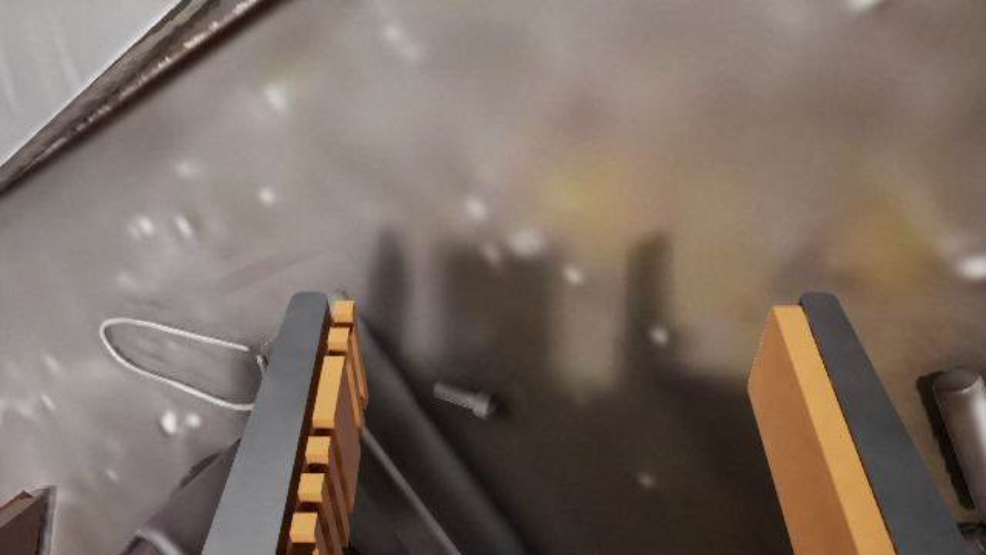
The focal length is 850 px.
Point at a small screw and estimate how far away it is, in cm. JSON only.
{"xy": [486, 401], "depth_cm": 20.2}
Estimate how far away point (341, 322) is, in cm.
9.1
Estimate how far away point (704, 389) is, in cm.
18.2
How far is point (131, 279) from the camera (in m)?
0.25
